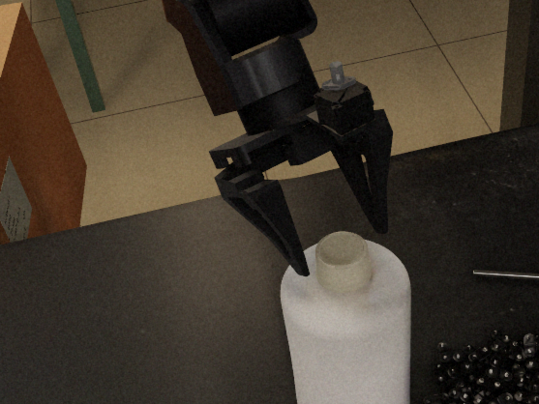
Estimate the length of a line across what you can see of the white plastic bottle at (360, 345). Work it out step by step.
Actual size ≈ 9.0 cm
Endpoints: (290, 351), (410, 341)
Size in pixels = √((410 − 290)² + (351 − 341)²) = 120 px
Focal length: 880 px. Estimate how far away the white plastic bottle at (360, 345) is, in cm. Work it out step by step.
Depth = focal length × actual size ÷ size in pixels = 880 × 9.0 ÷ 120 = 66.0 cm
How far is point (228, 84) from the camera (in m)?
0.550
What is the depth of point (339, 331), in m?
0.611
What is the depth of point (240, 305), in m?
0.844
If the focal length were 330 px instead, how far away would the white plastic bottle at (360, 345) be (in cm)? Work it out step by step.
Depth = focal length × actual size ÷ size in pixels = 330 × 9.0 ÷ 120 = 24.8 cm
